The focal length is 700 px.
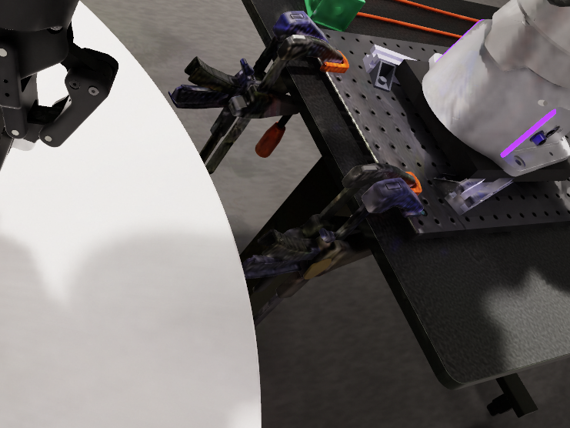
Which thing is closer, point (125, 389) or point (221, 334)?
point (125, 389)

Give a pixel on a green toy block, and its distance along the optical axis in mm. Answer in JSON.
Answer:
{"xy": [331, 6], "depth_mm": 877}

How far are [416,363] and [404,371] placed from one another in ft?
0.171

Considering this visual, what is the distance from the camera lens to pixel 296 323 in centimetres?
161.6

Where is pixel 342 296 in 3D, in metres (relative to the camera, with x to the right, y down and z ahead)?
(0.141, 0.203, 1.744)

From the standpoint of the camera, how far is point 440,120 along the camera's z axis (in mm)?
792

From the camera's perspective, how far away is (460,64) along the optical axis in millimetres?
785

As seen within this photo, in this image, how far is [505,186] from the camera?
856mm

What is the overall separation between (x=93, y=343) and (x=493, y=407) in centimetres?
142.8

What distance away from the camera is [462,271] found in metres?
0.738

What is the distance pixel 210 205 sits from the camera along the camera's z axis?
633 millimetres

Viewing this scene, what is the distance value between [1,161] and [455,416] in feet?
4.936

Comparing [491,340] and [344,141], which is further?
[344,141]

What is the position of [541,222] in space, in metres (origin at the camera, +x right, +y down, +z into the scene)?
(0.303, 0.010, 0.850)

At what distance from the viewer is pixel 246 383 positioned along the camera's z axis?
0.541m

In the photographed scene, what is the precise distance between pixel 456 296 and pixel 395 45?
0.386 metres

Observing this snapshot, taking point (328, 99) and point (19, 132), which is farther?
point (328, 99)

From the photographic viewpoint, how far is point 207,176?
653mm
